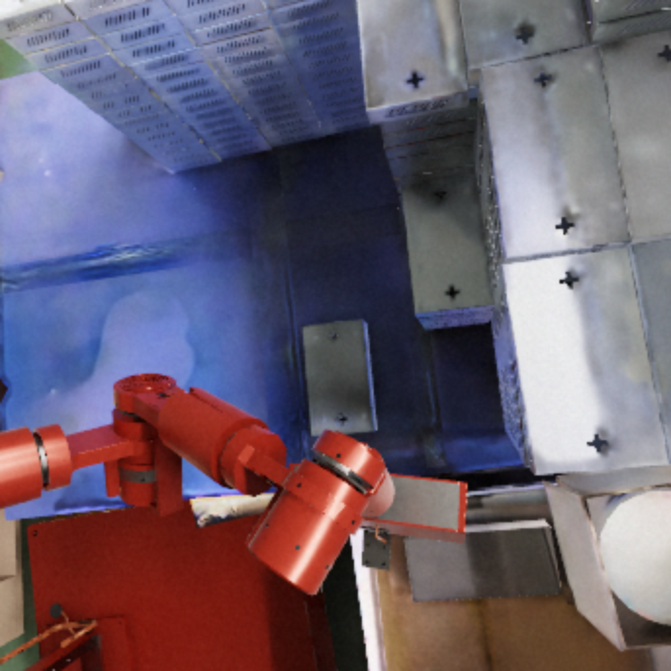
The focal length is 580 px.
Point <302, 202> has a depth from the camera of 95.5 cm.
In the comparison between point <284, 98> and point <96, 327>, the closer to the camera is point <284, 98>.
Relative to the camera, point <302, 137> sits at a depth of 95.2 cm.
